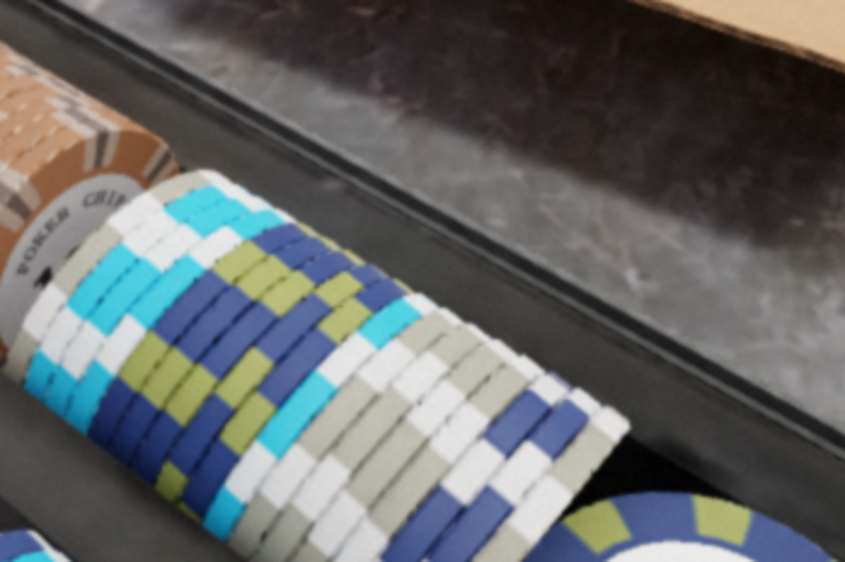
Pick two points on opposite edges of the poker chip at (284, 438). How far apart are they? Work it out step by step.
Physical span ≈ 3.4 cm
Endpoints: (203, 526), (420, 293)
Span in the image = √((420 - 203)² + (526 - 293)²) = 318 px
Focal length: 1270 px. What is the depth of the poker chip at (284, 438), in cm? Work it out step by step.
Distance from the camera = focal length · physical span / span in the image = 1270 · 3.4 / 318 = 13.6 cm
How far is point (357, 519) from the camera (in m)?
0.121
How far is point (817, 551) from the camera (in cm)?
12.9
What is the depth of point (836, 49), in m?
0.200
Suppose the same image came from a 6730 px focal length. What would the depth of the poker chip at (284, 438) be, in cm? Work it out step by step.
Distance from the camera = focal length · physical span / span in the image = 6730 · 3.4 / 318 = 72.0 cm
